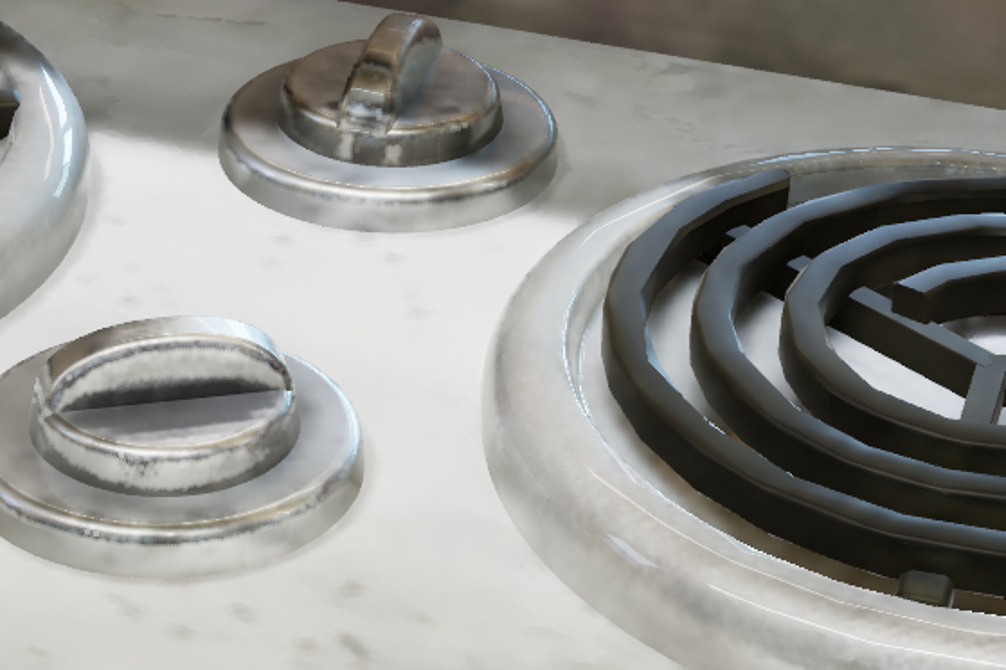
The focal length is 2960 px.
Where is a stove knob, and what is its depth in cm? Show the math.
Pixel: (96, 427)
Endpoints: (30, 406), (298, 406)
Size in the image = 298 - 30 = 268 px
Physical size ≈ 3.5 cm
Distance from the camera = focal length × physical size / size in the image = 2960 × 3.5 / 268 = 38.7 cm
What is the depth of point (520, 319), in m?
0.40
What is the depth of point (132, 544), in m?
0.37
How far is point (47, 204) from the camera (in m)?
0.43
